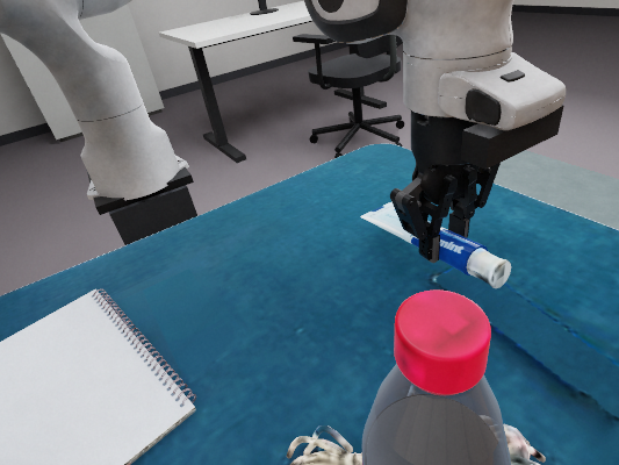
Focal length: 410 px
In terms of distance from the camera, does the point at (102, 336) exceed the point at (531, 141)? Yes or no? Yes.
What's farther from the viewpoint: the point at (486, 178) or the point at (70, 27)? The point at (70, 27).
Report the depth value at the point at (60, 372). About 448 mm.
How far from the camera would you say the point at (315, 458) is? About 306 mm.
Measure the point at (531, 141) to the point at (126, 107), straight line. About 618 mm.
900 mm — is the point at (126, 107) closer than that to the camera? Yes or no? Yes.
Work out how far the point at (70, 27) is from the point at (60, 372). About 468 mm.
